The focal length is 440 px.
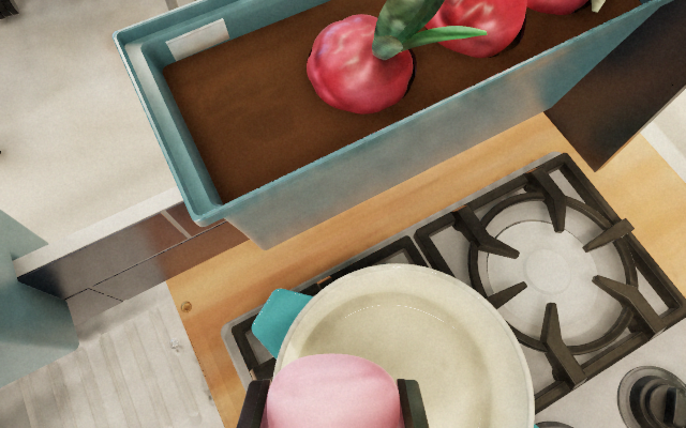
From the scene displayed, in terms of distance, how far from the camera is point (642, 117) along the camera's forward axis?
296 millimetres

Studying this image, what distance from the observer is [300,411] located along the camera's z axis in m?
0.122

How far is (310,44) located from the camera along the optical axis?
0.718 ft

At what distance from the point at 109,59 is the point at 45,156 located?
11.43 inches

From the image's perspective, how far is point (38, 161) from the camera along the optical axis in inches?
39.45

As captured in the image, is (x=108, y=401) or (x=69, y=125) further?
(x=69, y=125)

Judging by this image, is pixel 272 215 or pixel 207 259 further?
pixel 207 259

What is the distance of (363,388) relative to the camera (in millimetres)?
126

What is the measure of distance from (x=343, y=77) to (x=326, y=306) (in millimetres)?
127

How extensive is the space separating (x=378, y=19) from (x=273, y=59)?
0.228 ft

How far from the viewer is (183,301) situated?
1.045 ft

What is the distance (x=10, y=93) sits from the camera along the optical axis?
106.8cm

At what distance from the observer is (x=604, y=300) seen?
0.309 metres

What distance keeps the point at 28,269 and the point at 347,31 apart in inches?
7.75

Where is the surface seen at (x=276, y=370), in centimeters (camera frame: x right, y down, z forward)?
(-3.2, 7.5, 21.3)

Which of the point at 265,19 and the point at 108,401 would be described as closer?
the point at 265,19

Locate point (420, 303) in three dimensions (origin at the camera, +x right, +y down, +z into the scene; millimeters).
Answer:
(49, 56, 279)

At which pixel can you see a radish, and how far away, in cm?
(363, 76), 19.4 cm
